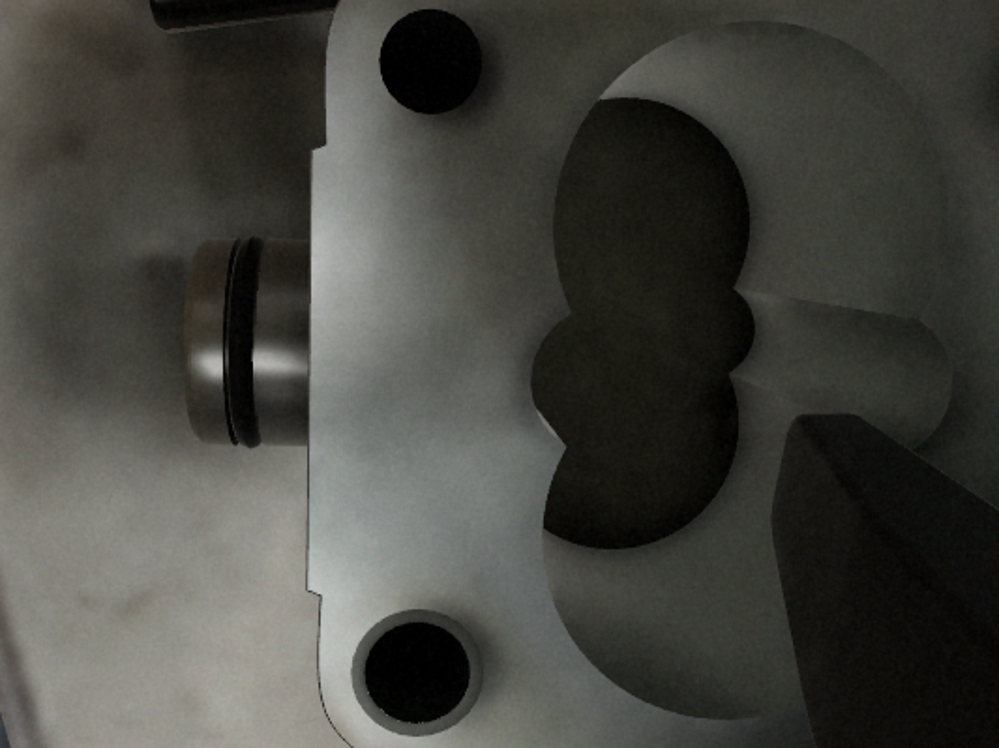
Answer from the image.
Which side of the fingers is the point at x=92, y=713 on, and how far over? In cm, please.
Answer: About 4.8 cm left, I think.
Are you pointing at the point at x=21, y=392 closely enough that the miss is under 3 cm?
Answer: No.
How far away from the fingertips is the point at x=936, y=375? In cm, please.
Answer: About 8.1 cm straight-line.
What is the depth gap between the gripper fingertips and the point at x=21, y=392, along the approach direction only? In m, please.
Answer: 0.091 m ahead.
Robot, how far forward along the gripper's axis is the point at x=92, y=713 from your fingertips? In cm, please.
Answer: Roughly 6.6 cm ahead of the tips.
